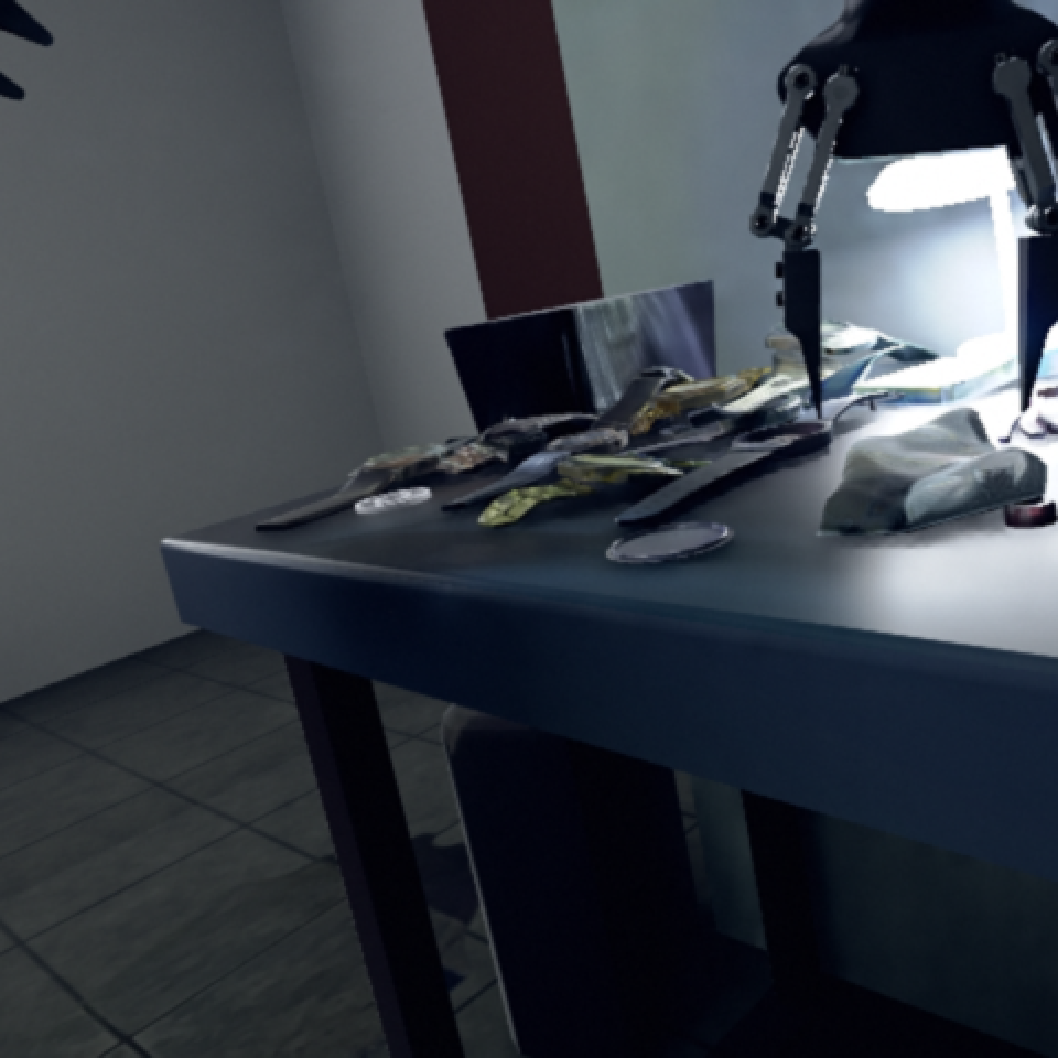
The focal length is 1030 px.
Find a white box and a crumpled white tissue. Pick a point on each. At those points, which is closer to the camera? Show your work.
White box: at (968, 378), depth ≈ 54.7 cm
Crumpled white tissue: at (891, 492), depth ≈ 32.6 cm
Depths: 32.6 < 54.7
Closer: crumpled white tissue
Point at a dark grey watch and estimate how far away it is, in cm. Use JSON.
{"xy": [816, 439], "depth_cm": 47.1}
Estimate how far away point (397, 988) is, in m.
0.630
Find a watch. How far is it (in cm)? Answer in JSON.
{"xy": [710, 393], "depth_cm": 59.9}
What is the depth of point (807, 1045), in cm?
92.1
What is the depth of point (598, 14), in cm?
86.7
